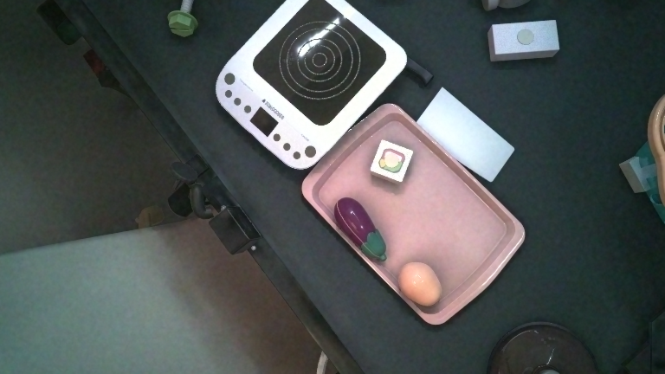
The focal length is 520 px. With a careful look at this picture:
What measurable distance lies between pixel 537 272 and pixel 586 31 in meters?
0.286

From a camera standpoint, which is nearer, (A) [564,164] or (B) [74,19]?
(A) [564,164]

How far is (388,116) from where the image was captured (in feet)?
1.927

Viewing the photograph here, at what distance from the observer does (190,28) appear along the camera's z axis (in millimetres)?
600

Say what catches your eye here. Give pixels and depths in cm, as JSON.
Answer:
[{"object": "flat white slab", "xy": [462, 135], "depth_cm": 58.4}, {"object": "small white block", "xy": [386, 164], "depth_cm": 56.5}, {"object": "egg", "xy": [420, 274], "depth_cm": 52.9}, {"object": "purple eggplant", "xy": [344, 211], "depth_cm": 55.0}, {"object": "green screw", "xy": [187, 27], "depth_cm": 59.9}, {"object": "white induction cooker", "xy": [280, 74], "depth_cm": 57.4}]

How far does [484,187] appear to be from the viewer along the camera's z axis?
1.864 ft

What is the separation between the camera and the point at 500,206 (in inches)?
22.21

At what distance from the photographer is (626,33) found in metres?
0.599

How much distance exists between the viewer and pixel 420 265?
21.20 inches

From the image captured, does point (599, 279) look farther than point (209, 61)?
No

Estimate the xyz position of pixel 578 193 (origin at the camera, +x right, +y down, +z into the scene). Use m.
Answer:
(0.274, 0.007, 0.575)

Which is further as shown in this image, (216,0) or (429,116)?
(216,0)

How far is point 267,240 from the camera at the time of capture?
22.92 inches

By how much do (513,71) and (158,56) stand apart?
0.420 meters

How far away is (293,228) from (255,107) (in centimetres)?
14.1

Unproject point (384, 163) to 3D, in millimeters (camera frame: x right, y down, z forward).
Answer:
(56, -26, 565)

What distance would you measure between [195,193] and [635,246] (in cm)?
48.4

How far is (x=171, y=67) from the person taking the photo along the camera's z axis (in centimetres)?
61.9
